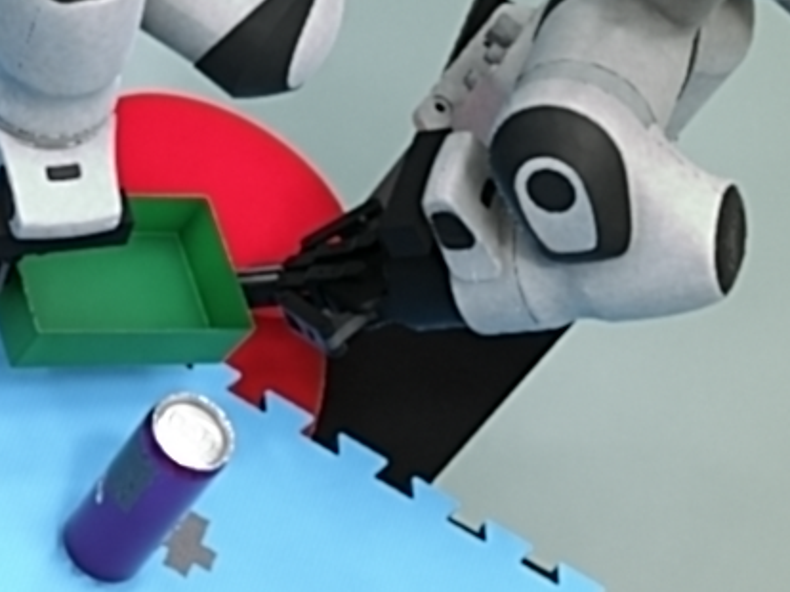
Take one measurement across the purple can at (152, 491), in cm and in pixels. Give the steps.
Actual size: about 5.8 cm
Edges: (111, 458), (183, 517)
Apparent size = sqrt((183 - 111)^2 + (517 - 458)^2) = 93 px
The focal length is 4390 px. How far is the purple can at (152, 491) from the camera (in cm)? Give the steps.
Distance = focal length * actual size / apparent size = 4390 * 5.8 / 93 = 273.8 cm
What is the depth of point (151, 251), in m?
2.876
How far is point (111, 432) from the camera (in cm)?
285.3
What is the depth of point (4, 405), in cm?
283.0
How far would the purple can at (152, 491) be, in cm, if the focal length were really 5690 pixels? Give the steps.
Distance = focal length * actual size / apparent size = 5690 * 5.8 / 93 = 354.9 cm
